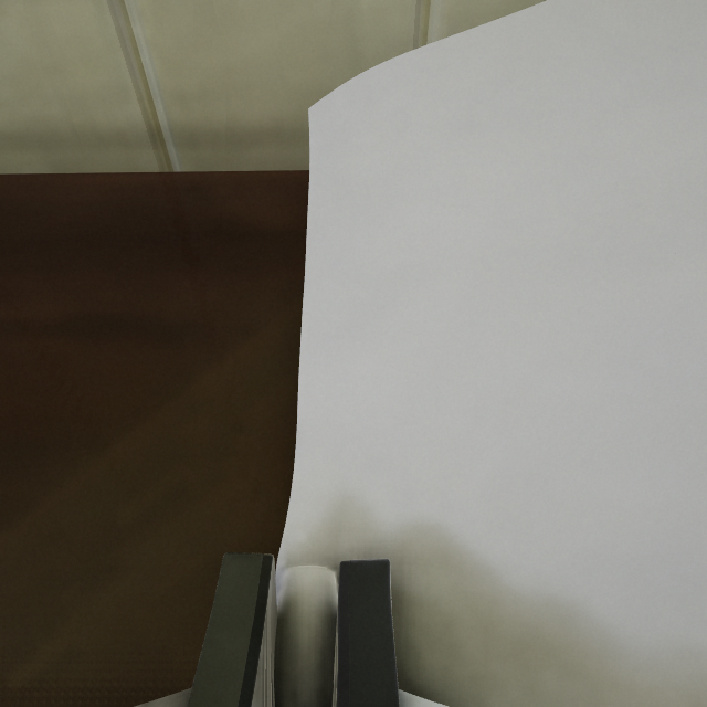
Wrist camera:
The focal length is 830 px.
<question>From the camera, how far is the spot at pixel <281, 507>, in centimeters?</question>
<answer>About 19.7 centimeters from the camera.</answer>
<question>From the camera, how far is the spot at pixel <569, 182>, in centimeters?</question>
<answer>About 15.1 centimeters from the camera.</answer>
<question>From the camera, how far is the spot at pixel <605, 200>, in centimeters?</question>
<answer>About 14.5 centimeters from the camera.</answer>
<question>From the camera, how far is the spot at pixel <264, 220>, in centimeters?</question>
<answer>About 23.9 centimeters from the camera.</answer>
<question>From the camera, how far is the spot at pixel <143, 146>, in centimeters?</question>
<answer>About 27.2 centimeters from the camera.</answer>
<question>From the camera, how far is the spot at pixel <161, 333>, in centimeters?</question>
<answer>About 22.0 centimeters from the camera.</answer>
